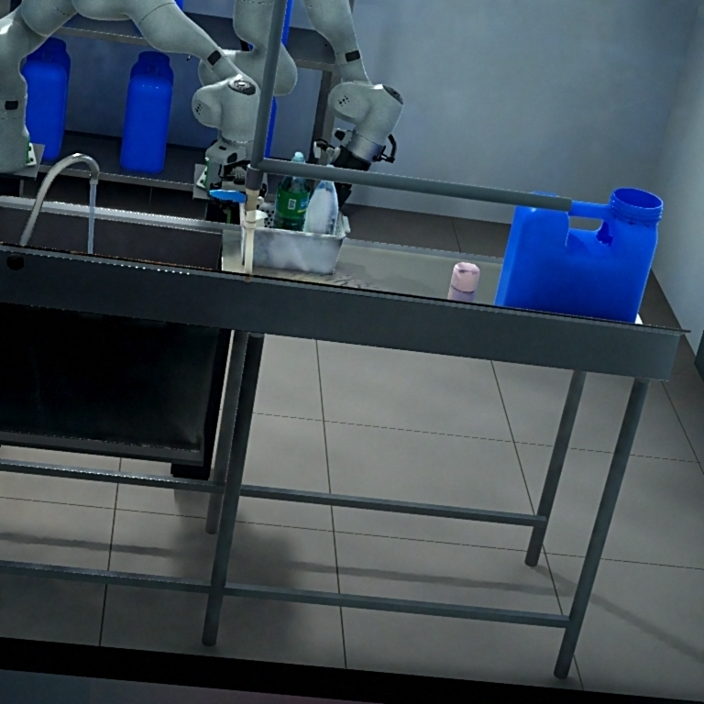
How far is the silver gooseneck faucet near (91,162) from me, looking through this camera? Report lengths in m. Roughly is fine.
3.8 meters
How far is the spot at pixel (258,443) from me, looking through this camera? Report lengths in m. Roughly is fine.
5.2 meters
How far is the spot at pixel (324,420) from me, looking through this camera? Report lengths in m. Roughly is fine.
5.4 meters
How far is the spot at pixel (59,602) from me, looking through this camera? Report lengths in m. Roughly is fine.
4.3 meters
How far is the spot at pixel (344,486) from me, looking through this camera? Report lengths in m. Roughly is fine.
5.0 meters
